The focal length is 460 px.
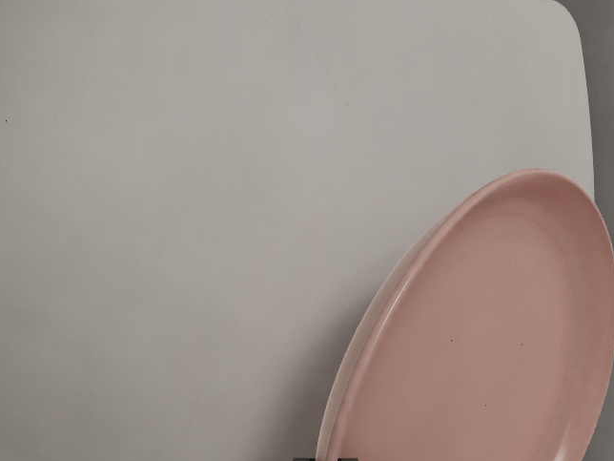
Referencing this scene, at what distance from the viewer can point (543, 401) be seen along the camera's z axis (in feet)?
0.700

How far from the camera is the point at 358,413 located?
0.142 metres

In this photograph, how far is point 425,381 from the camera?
158 millimetres

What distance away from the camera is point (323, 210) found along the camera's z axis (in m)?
0.239

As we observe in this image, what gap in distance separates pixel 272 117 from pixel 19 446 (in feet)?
0.700

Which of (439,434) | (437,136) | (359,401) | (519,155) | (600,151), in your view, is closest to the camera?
(359,401)

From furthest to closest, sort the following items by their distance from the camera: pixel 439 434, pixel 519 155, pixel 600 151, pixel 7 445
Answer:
pixel 600 151 → pixel 519 155 → pixel 7 445 → pixel 439 434

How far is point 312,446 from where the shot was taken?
0.810 ft

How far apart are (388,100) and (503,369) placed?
153mm

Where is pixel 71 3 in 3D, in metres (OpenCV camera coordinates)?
(-0.113, -0.109, 0.185)

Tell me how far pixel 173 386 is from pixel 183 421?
21mm

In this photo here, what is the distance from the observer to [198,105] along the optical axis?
0.212m

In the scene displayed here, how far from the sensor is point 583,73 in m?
0.309

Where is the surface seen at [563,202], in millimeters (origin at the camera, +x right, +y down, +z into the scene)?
(112, -13, 181)

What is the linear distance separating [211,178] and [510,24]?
22.7 cm

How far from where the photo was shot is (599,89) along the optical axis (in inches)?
13.18

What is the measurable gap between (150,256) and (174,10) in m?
0.119

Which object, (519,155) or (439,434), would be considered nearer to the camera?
(439,434)

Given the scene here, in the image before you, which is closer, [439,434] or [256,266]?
[439,434]

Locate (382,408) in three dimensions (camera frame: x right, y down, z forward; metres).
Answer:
(0.025, 0.060, 0.148)

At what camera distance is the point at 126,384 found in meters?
0.208

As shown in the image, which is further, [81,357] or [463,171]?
[463,171]

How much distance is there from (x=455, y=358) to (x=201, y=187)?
0.446 ft
